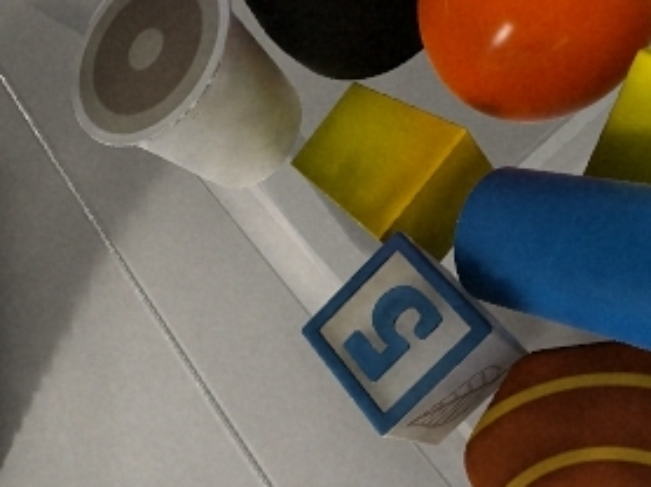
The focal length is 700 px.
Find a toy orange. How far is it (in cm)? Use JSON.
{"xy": [539, 15], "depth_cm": 12.8}
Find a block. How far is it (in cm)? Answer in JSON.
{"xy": [443, 364], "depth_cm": 13.0}
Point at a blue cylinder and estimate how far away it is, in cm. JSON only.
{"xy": [558, 237], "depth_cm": 12.3}
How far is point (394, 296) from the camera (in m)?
0.139
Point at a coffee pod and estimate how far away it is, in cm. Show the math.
Location: (151, 29)
Edges: (101, 142), (255, 39)
Span in pixels = sqrt((255 - 101)^2 + (142 - 39)^2) = 185 px
Actual span: about 4.5 cm
Depth = focal length * actual span / span in pixels = 700 * 4.5 / 185 = 17.0 cm
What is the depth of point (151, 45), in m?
0.169
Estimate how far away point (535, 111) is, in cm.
14.5
